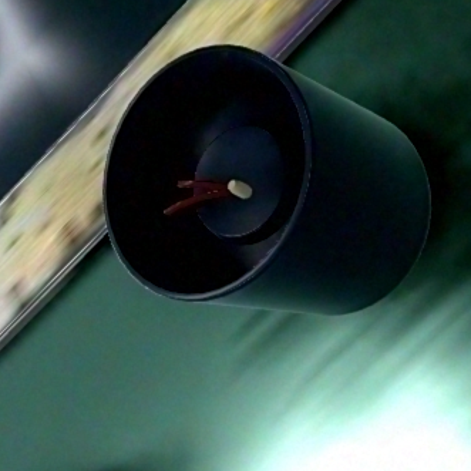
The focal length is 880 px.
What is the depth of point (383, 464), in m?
0.247
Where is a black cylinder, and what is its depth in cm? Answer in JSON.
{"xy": [293, 199], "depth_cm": 22.0}
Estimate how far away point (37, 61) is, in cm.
34.7
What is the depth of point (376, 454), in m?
0.249
